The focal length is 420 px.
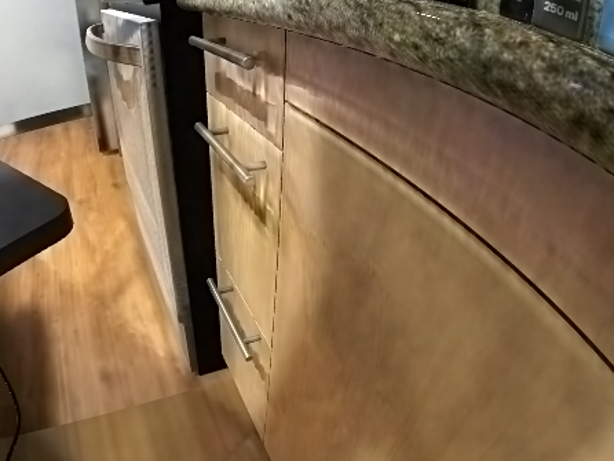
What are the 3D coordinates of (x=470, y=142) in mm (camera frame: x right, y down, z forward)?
(86, -47, 207)

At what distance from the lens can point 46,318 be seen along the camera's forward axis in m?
1.053

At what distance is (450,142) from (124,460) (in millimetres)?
885

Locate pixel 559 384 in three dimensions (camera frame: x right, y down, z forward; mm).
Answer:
(129, 68, 173)

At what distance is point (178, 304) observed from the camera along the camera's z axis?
81.1cm

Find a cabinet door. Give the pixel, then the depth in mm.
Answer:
(441, 406), 260 mm

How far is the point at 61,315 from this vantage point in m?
1.071

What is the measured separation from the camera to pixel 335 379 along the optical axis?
40.5cm

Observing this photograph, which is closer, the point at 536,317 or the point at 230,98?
the point at 536,317

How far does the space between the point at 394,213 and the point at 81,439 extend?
34.74 inches

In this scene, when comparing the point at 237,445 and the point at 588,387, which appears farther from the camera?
the point at 237,445

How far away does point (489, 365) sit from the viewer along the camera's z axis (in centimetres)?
21.8

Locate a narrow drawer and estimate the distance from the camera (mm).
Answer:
(253, 373), 693 mm

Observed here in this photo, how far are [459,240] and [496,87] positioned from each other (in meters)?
0.101

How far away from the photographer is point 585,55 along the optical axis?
11.5cm

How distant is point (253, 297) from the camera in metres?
0.601

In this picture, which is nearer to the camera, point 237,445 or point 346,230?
point 346,230

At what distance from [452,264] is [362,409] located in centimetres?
19.3

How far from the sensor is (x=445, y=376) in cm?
25.4
